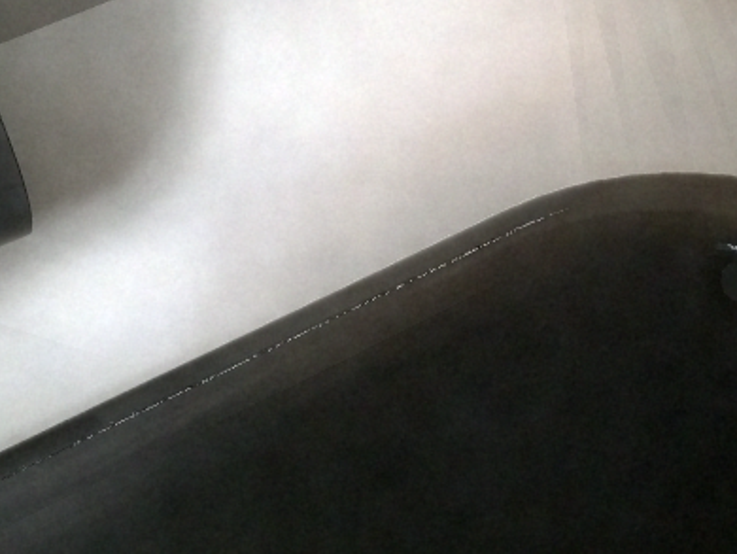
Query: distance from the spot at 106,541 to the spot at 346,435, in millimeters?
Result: About 25 millimetres, straight-line.
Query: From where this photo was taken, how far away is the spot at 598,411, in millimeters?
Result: Maybe 172 millimetres.
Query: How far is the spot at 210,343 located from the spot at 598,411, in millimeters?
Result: I'd say 42 millimetres.
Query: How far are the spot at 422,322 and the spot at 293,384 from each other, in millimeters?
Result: Just about 14 millimetres.
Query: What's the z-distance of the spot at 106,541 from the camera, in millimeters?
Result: 150 millimetres from the camera.
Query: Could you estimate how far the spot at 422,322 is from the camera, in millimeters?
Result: Its depth is about 156 millimetres.
